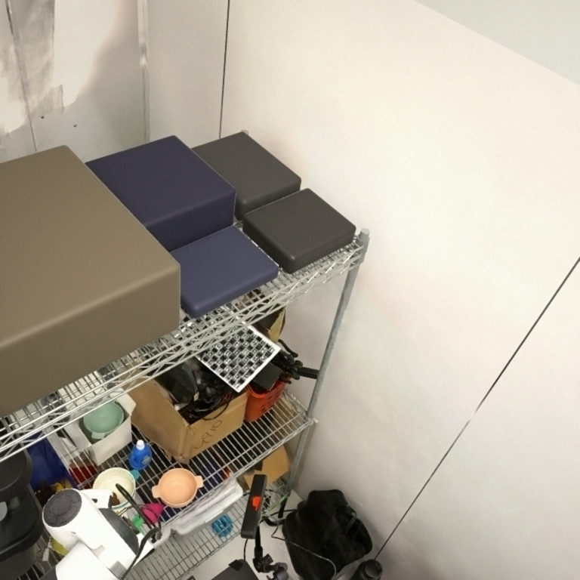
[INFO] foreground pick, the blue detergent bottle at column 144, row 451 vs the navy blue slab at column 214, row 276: The navy blue slab.
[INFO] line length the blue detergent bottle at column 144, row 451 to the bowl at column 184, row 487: 0.6 feet.
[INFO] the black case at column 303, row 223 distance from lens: 4.8 feet.
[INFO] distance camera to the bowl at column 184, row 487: 6.3 feet.
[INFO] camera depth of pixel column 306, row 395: 7.4 feet.
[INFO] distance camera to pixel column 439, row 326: 5.2 feet.
